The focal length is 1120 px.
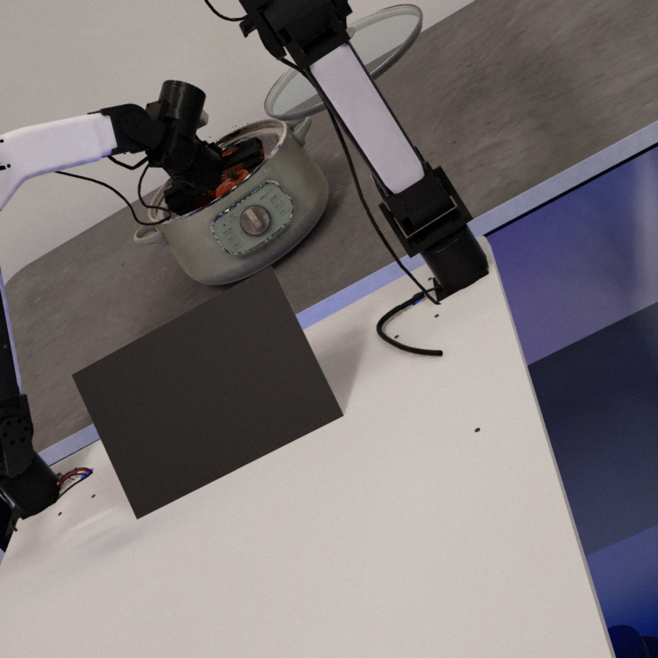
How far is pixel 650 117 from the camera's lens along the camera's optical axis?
132.0 centimetres

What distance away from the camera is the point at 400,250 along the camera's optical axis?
4.626 feet

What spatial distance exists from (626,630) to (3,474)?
0.86 meters

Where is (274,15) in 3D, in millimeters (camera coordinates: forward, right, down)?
(1039, -51, -290)

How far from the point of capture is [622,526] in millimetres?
1910

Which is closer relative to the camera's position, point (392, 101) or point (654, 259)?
point (392, 101)

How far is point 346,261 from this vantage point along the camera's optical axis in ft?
4.83

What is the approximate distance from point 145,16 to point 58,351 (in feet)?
2.10

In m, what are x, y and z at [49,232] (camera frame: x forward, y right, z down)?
(2.224, -0.554, -0.190)

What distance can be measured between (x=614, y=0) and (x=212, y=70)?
2.475 ft

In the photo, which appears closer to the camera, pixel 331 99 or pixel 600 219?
pixel 331 99

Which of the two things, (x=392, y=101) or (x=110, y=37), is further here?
(x=110, y=37)

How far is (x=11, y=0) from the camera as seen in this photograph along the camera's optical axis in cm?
198.6

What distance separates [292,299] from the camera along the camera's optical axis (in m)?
1.48

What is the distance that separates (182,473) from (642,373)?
1239 millimetres

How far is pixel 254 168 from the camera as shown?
5.165ft

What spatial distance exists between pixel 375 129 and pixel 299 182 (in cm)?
43.5

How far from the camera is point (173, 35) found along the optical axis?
2.02 m

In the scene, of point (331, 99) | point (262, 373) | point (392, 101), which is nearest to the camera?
point (331, 99)

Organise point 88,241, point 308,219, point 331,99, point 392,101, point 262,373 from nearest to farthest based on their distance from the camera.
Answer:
1. point 331,99
2. point 262,373
3. point 308,219
4. point 392,101
5. point 88,241

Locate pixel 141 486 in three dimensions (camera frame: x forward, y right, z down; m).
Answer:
(1.230, -0.206, 0.173)

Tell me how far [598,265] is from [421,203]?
1169 mm

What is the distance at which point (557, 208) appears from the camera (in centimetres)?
221.5
